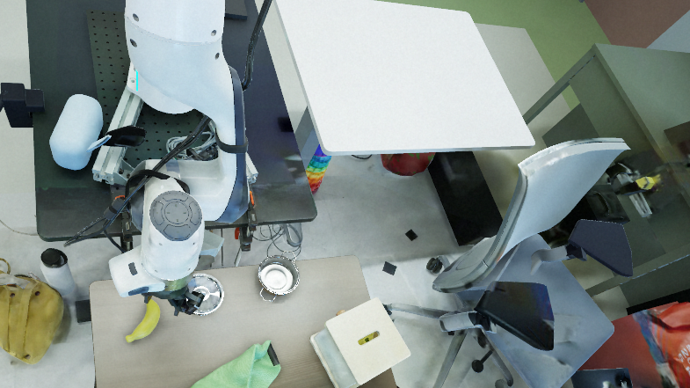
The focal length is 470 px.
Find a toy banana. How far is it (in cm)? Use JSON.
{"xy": [154, 316], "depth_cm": 94.9}
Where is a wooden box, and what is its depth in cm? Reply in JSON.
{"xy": [340, 365], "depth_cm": 100.1}
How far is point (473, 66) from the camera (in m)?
1.709
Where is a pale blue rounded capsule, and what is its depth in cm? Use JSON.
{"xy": [66, 140], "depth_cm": 92.0}
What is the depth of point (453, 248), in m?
2.263
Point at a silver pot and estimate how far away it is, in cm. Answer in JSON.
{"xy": [273, 274], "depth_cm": 111.2}
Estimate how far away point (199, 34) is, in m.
0.527
